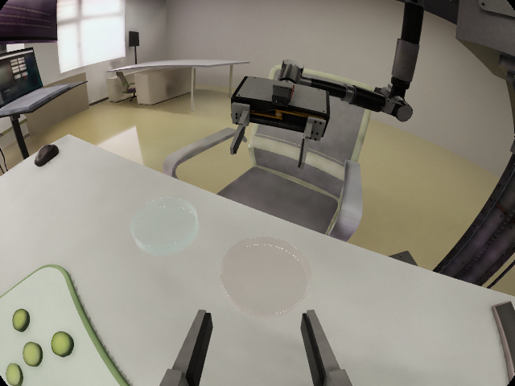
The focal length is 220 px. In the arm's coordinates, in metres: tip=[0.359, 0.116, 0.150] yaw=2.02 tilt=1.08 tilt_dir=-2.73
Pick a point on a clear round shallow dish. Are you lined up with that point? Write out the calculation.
Clear round shallow dish: pixel (260, 286)
Spot straight below the gripper: (248, 353)
Gap right in the picture ≈ 0.012 m
Gap up in the picture ≈ 0.078 m
Picture right, in the arm's axes = (cos(yaw), sin(yaw)) = (cos(2.02), sin(2.02)) = (-0.434, 0.901)
Picture up, in the arm's axes = (-sin(yaw), cos(yaw)) = (-0.901, -0.434)
Move = gap right × picture right + gap up × picture up = 0.012 × (-0.434, 0.901) + 0.078 × (-0.901, -0.434) = (-0.075, -0.023) m
New position = tip + move = (0.359, 0.116) + (-0.075, -0.023) = (0.284, 0.093) m
Length of the move = √((-0.075)² + (-0.023)²) = 0.078 m
Lined up (within 0.02 m)? 0.078 ≥ 0.02, so no
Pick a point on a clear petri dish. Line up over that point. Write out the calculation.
Clear petri dish: pixel (164, 226)
Spot straight below the gripper: (248, 353)
Gap right in the picture ≈ -0.125 m
Gap up in the picture ≈ 0.159 m
Picture right, in the arm's axes = (cos(yaw), sin(yaw)) = (cos(2.02), sin(2.02)) = (-0.434, 0.901)
Picture up, in the arm's axes = (-sin(yaw), cos(yaw)) = (-0.901, -0.434)
Move = gap right × picture right + gap up × picture up = -0.125 × (-0.434, 0.901) + 0.159 × (-0.901, -0.434) = (-0.089, -0.182) m
New position = tip + move = (0.359, 0.116) + (-0.089, -0.182) = (0.270, -0.066) m
Length of the move = √((-0.089)² + (-0.182)²) = 0.203 m
Lined up to begin with (within 0.02 m)? 0.203 ≥ 0.02, so no
